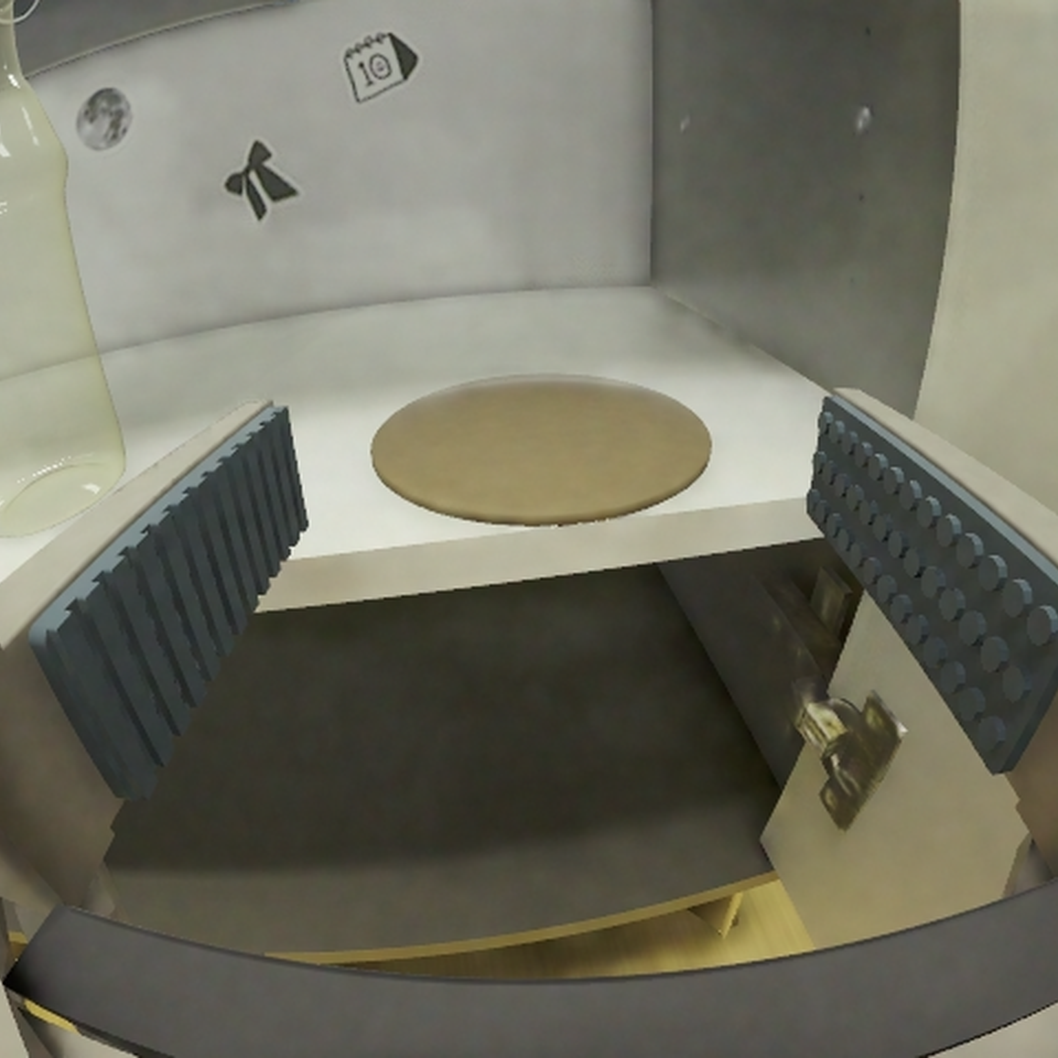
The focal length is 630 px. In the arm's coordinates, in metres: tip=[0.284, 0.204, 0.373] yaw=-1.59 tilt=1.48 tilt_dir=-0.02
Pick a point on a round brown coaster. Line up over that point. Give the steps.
Round brown coaster: at (477, 452)
Where the gripper would land: (555, 1015)
Gap right in the picture ~ -0.019 m
Gap up in the picture ~ 0.064 m
Picture right, in the arm's axes = (cos(yaw), sin(yaw)) = (cos(-1.59), sin(-1.59)) = (-0.019, -1.000)
Picture up, in the arm's axes = (-sin(yaw), cos(yaw)) = (1.000, -0.019)
Move = gap right * picture right + gap up * picture up = -0.019 * (-0.019, -1.000) + 0.064 * (1.000, -0.019) = (0.064, 0.018) m
Target = tip + move = (0.284, 0.204) + (0.064, 0.018) = (0.348, 0.222) m
Distance to move = sqrt(0.064**2 + 0.018**2) = 0.066 m
Lined up before the move (within 0.02 m)? 0.066 >= 0.02, so no
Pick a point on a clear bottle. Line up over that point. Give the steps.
Clear bottle: at (51, 455)
Where the gripper would land: (555, 1015)
Gap right in the picture ~ -0.140 m
Gap up in the picture ~ 0.039 m
Picture right, in the arm's axes = (cos(yaw), sin(yaw)) = (cos(-1.59), sin(-1.59)) = (-0.019, -1.000)
Picture up, in the arm's axes = (-sin(yaw), cos(yaw)) = (1.000, -0.019)
Move = gap right * picture right + gap up * picture up = -0.140 * (-0.019, -1.000) + 0.039 * (1.000, -0.019) = (0.042, 0.139) m
Target = tip + move = (0.284, 0.204) + (0.042, 0.139) = (0.326, 0.343) m
Distance to move = sqrt(0.042**2 + 0.139**2) = 0.145 m
Lined up before the move (within 0.02 m)? 0.145 >= 0.02, so no
